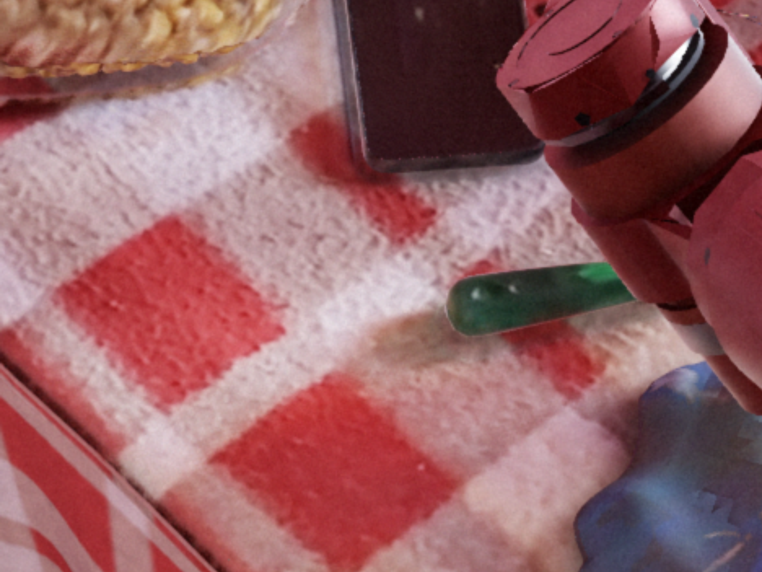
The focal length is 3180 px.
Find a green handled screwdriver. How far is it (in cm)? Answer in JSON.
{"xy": [495, 313], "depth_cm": 122.3}
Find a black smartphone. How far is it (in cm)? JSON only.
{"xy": [437, 90], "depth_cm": 130.8}
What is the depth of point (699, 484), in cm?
117.2
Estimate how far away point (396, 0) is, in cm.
134.0
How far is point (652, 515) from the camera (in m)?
1.16
